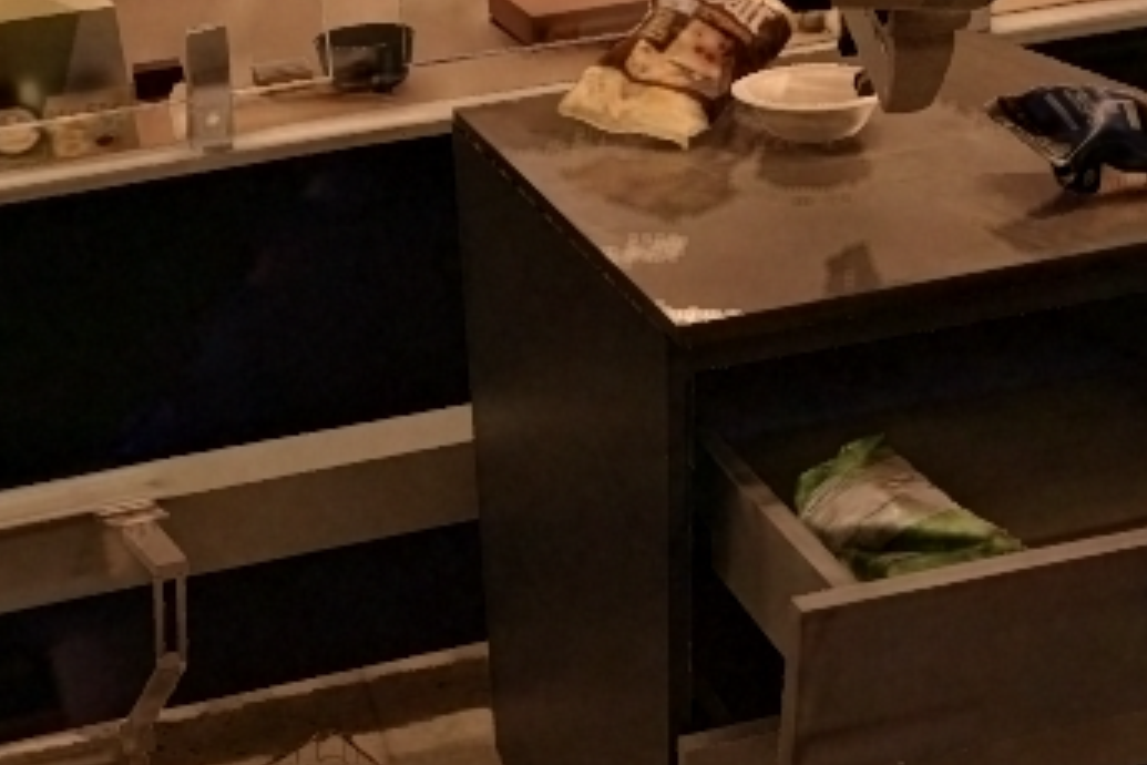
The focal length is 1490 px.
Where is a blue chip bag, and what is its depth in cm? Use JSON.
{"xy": [1092, 157], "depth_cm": 118.7}
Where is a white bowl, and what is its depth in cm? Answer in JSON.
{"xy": [789, 111], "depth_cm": 136.9}
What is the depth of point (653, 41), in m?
1.450
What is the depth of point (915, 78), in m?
1.173
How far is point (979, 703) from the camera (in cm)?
101.7
